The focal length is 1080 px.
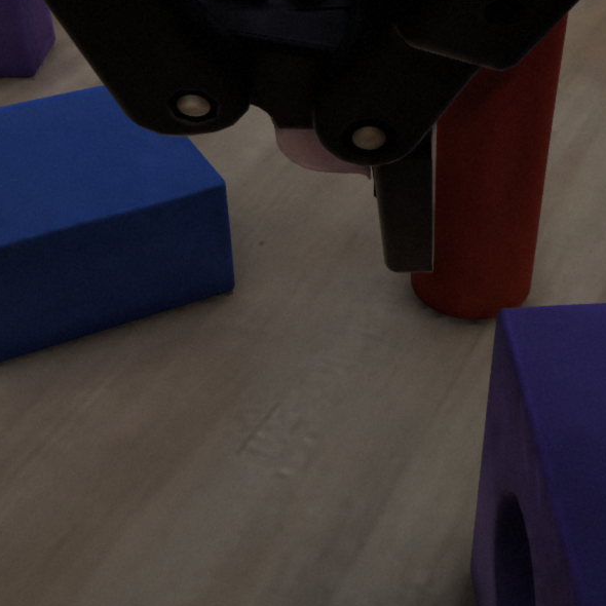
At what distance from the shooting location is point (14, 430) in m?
0.286

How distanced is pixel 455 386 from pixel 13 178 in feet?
0.450

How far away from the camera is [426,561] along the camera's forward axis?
0.809 feet

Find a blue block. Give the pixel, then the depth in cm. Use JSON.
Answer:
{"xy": [105, 229], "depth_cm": 29.8}

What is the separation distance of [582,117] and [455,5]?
1.115 ft

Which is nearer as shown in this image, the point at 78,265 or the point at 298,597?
the point at 298,597

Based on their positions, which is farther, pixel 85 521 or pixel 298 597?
pixel 85 521

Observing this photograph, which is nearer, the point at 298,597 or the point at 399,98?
the point at 399,98

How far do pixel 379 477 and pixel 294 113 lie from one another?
0.158 m

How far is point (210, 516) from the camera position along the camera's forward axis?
26.0 centimetres

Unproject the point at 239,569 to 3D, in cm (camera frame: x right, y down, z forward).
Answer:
(-1.4, 6.1, 24.7)

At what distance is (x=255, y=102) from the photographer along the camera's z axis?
0.123 meters

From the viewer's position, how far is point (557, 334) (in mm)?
189

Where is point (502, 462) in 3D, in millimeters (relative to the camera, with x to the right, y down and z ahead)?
(37, 30, 197)

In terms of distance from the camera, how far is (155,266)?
31.2cm

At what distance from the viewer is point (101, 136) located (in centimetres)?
33.0

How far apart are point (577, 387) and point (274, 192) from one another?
0.212m

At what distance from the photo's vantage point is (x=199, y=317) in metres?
0.322
